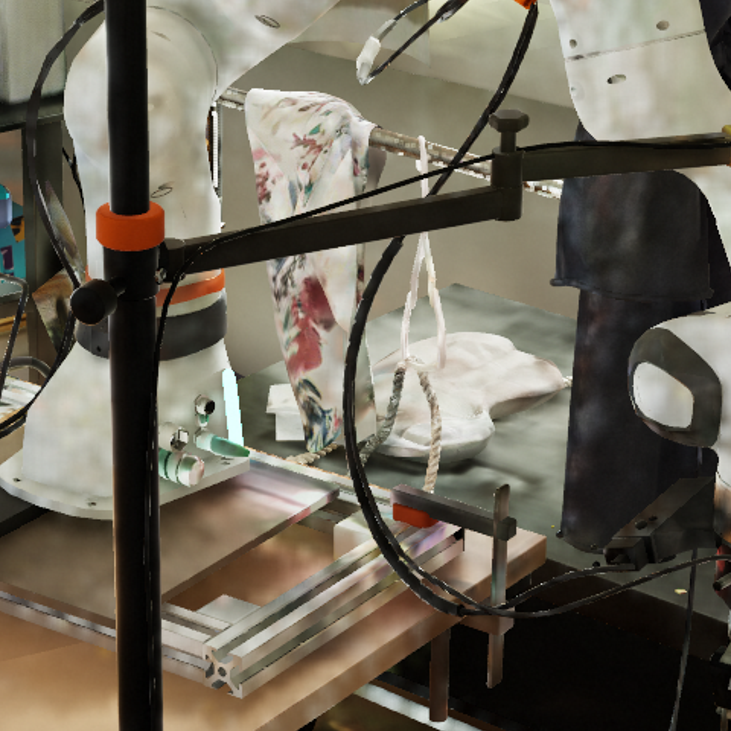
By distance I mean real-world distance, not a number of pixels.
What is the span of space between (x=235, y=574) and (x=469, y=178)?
1736 millimetres

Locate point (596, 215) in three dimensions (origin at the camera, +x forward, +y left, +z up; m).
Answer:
(2.657, -0.197, 0.128)

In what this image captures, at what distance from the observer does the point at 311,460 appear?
134.31 inches

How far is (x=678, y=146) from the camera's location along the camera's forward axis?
2.161 meters

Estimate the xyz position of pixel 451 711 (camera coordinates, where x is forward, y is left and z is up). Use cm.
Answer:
(383.1, -10.6, -42.8)

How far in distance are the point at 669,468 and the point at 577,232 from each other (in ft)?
0.925

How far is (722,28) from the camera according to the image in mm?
2674

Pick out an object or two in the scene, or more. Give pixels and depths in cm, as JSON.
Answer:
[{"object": "white coat hanger", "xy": [442, 352], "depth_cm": 293.6}, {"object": "white rope", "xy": [434, 443], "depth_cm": 328.4}, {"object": "clothes rack", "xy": [390, 698], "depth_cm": 362.1}]

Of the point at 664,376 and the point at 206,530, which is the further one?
the point at 206,530

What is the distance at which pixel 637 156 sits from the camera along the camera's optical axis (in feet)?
7.108

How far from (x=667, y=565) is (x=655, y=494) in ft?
1.212

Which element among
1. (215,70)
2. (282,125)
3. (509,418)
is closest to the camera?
(215,70)

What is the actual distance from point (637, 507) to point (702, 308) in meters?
0.201

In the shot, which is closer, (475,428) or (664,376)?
(664,376)

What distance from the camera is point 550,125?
13.540ft

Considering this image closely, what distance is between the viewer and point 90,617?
240.6cm

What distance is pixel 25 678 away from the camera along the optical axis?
7.884 ft

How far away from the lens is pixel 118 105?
196.9 cm
